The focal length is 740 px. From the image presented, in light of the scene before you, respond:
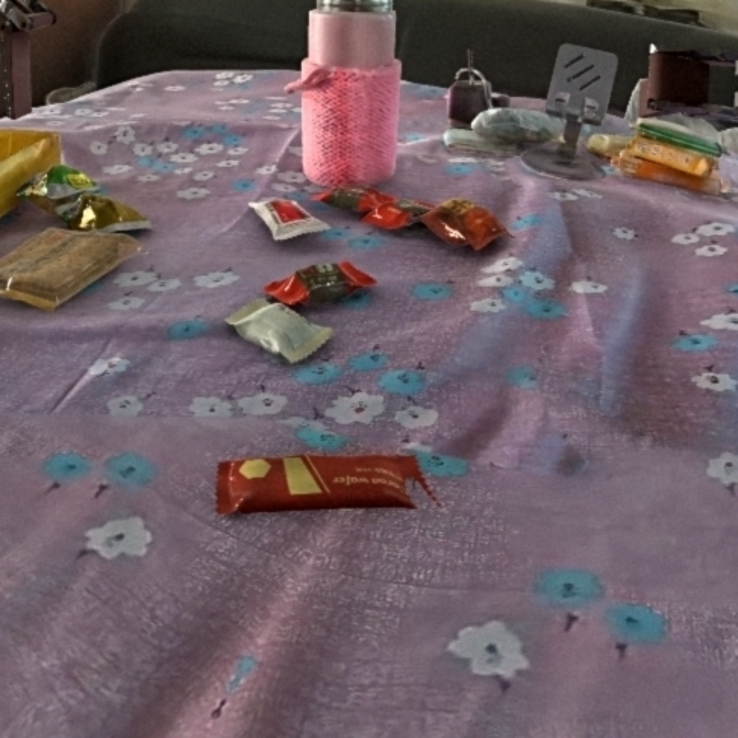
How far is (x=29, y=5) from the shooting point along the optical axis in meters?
0.435

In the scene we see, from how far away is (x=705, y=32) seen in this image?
1.546m

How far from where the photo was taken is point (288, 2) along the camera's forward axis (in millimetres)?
1741

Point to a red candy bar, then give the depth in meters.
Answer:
(322, 472), 0.285 meters

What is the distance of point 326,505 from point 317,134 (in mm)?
384

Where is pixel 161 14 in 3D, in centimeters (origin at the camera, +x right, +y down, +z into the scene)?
(-56.9, -99.6, 183.8)

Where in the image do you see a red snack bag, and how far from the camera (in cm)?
(455, 220), 49.9 cm

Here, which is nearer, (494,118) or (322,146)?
(322,146)

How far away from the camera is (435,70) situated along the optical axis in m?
1.701

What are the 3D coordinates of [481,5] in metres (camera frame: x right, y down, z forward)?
(0.269, -0.897, 1.647)

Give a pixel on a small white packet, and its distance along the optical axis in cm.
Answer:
[288, 341], 36.9 cm

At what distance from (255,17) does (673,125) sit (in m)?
1.411

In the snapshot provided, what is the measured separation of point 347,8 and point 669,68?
305mm

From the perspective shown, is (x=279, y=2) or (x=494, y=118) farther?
(x=279, y=2)

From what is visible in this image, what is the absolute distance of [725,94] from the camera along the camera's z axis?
1506 millimetres

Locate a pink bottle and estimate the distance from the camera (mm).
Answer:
[335,153], 574 mm

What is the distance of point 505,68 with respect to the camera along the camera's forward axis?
5.470 feet

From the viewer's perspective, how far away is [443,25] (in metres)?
1.659

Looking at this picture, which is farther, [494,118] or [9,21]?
[494,118]

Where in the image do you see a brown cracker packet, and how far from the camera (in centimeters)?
(34,279), 40.3 centimeters

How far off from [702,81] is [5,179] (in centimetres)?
49.1

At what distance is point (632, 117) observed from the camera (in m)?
1.291
